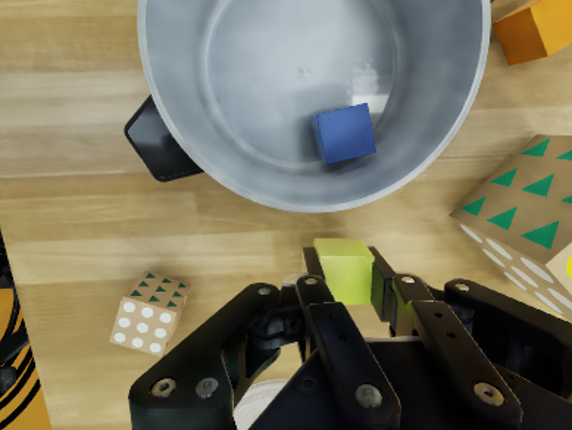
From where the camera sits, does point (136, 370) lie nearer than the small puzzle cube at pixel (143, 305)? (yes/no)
no

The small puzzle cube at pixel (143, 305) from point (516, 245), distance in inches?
Somewhere around 7.3 in.

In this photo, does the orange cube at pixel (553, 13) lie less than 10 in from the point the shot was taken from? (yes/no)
yes

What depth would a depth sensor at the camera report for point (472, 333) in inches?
Point (472, 333) sits about 4.8 in away.

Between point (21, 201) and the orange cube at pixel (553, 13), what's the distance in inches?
About 11.6 in.

